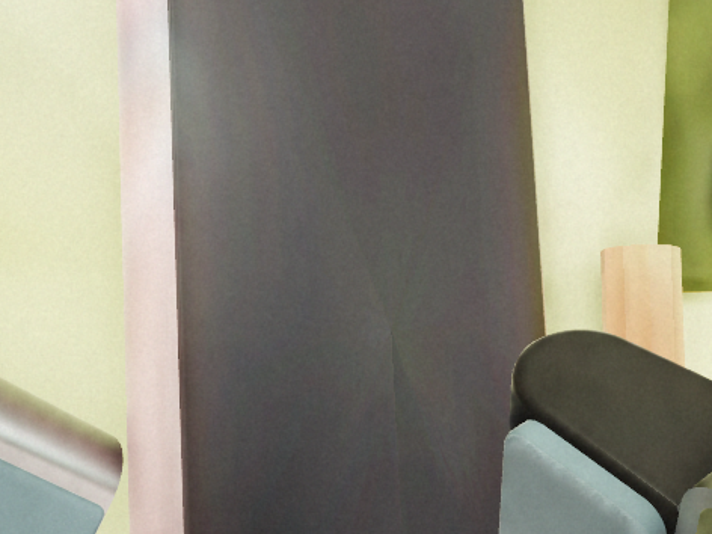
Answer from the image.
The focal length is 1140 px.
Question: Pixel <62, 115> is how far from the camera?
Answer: The camera is 18.8 cm from pixel <62, 115>.

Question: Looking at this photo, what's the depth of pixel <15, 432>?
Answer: Somewhere near 12.3 cm.

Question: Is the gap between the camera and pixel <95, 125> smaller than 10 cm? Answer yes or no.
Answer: no

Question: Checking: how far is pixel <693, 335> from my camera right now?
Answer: Looks like 18.6 cm.

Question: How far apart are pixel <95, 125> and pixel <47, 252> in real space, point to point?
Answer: About 2.2 cm.

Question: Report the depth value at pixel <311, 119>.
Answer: I'd estimate 14.9 cm.

